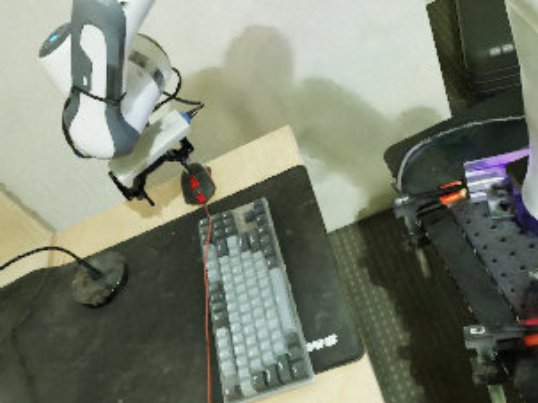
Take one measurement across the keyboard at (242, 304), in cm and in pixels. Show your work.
True span ≈ 13.1 cm
Edge pixels: (211, 313), (292, 291)
Span in the image = √((292 − 211)² + (313 − 291)²) = 84 px
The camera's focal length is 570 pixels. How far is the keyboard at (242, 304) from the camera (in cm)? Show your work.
Depth = focal length × true span / span in the image = 570 × 13.1 / 84 = 88.9 cm
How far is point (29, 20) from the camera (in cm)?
126.2
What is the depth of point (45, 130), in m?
1.479
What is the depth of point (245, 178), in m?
1.091
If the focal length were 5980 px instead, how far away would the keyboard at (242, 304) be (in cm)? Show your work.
Depth = focal length × true span / span in the image = 5980 × 13.1 / 84 = 932.6 cm
